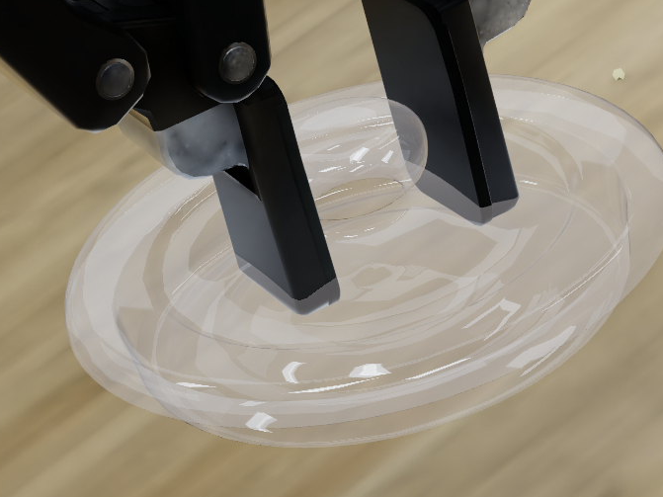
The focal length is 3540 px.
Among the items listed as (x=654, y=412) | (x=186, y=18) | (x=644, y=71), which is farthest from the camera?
(x=644, y=71)

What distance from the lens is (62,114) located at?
47.4cm

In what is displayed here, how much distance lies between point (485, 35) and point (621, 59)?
0.138 metres

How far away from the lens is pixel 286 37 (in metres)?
0.684

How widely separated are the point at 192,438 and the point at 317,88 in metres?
0.107

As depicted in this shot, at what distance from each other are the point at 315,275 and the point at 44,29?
0.205 feet

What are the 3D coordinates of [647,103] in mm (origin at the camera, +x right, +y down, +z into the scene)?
(56, -26, 631)

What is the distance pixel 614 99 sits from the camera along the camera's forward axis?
63.5 cm

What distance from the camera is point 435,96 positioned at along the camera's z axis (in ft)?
1.686

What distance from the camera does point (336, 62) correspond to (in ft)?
2.200

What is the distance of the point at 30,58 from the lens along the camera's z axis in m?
0.468

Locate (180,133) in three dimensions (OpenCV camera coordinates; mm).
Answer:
(-21, -16, 491)

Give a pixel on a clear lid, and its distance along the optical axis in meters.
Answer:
(597, 217), 0.508 meters

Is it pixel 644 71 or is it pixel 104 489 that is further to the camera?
pixel 644 71

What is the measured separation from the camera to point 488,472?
0.551 metres

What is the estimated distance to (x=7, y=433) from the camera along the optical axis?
59.4cm
